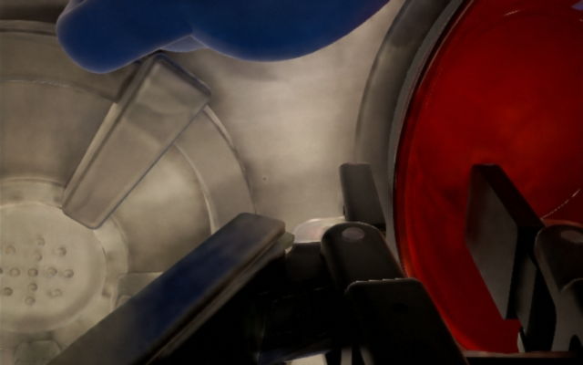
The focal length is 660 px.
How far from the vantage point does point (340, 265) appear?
0.112m

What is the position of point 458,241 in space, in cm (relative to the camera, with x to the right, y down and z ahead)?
(6.4, 2.2, 25.1)

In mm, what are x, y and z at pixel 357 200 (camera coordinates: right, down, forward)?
(14, 4, 142)

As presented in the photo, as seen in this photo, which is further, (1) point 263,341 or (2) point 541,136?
(2) point 541,136

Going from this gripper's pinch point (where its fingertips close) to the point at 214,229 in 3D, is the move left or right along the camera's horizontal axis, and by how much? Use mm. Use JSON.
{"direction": "left", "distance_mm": 54}

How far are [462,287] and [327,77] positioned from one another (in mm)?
96

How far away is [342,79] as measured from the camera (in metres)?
0.198

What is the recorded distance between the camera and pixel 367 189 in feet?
0.482

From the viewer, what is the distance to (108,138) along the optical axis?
0.163 m

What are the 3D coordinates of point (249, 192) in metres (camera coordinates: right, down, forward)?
(-0.012, 0.003, 0.191)

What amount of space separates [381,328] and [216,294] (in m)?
0.026

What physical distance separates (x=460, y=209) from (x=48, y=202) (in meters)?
0.153

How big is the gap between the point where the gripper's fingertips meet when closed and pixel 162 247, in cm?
7.6

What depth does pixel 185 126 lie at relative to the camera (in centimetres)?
16.6

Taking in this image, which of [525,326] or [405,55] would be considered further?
[405,55]

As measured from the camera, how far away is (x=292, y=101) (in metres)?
0.197

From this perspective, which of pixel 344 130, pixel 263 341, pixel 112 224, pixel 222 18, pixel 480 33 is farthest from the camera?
pixel 480 33

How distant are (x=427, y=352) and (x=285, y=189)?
12.6 cm

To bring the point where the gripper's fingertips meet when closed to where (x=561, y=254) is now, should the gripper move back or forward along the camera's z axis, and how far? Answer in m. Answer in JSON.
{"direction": "back", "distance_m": 0.053}

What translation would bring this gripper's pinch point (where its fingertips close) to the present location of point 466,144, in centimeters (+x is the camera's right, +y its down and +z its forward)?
(3.4, -1.8, 7.9)

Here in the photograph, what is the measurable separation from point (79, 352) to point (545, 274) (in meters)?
0.079

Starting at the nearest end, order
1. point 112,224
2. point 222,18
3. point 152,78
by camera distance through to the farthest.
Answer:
point 222,18, point 152,78, point 112,224

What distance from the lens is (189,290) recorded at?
0.321 feet

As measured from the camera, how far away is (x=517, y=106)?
24.9 cm

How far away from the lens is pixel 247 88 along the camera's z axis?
192 mm

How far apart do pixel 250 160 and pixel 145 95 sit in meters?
0.048

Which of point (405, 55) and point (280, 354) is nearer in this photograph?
point (280, 354)
